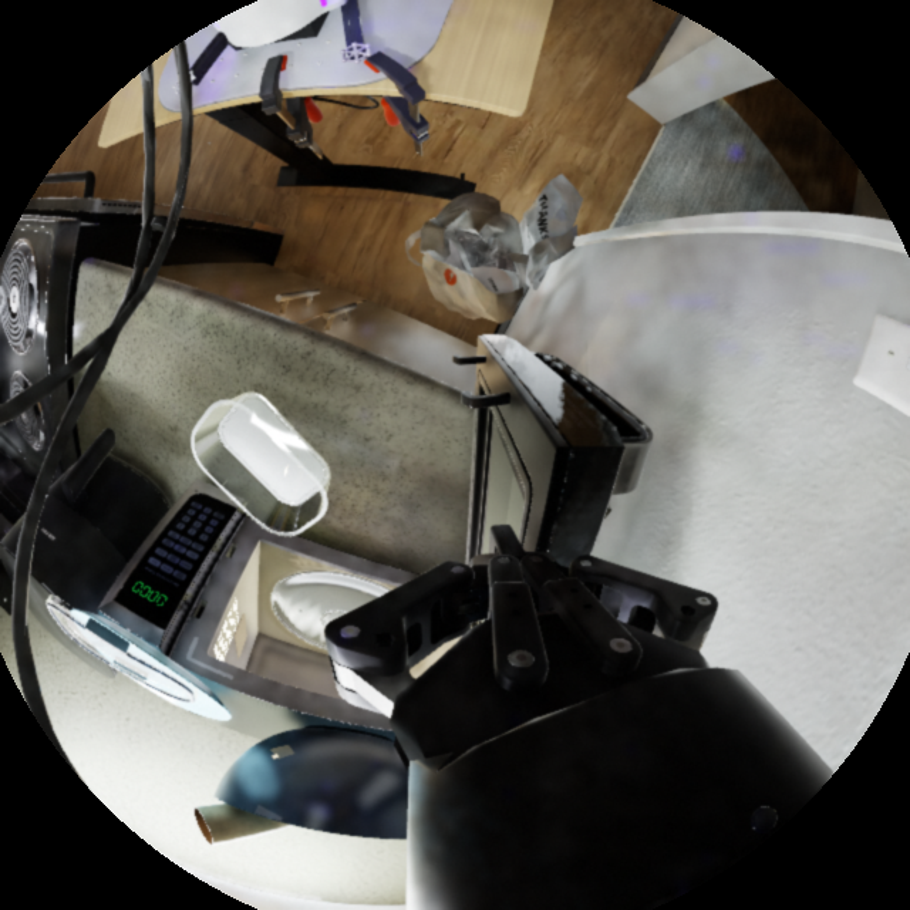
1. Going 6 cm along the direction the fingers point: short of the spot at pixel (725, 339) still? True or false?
true
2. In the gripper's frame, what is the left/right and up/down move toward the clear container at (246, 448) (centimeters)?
29.8 cm to the left, 0.9 cm up
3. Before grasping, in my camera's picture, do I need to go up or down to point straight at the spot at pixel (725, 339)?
up
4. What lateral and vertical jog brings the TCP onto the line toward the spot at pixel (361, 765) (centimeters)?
10.8 cm to the left, 24.6 cm down
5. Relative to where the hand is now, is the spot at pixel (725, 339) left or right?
right
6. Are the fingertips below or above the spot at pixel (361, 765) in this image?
above
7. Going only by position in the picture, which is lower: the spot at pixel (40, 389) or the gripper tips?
the gripper tips
